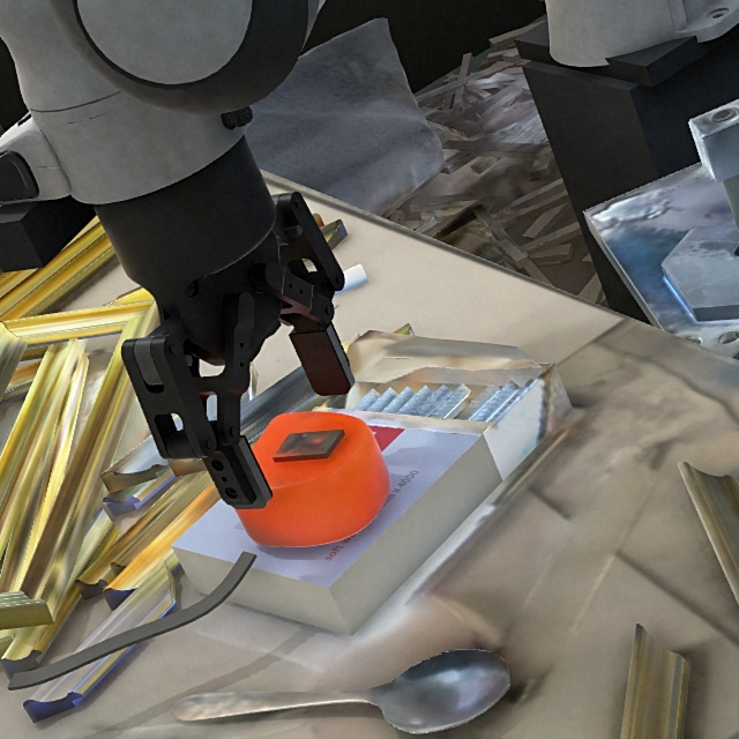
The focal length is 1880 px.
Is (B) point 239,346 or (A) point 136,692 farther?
(A) point 136,692

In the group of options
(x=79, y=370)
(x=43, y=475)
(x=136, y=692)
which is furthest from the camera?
(x=79, y=370)

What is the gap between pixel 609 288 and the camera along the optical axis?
4.983 ft

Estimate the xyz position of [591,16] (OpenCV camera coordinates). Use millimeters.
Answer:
(158, -251, 1337)

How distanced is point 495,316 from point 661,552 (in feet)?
0.923

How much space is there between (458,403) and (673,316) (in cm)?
17.4

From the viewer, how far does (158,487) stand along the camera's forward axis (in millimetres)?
1074

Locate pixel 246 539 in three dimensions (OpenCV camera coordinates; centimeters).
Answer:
(-6.1, 8.5, 93.2)

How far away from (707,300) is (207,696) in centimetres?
38.4

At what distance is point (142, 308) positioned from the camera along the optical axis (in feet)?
4.066

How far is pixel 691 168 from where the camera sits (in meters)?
1.251

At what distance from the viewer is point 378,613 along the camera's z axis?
892mm

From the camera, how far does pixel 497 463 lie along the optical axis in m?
0.944

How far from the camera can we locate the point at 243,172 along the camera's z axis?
82.5cm

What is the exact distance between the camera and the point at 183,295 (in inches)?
32.72

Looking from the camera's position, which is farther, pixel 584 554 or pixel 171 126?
pixel 584 554

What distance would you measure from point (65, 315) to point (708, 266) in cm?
42.7
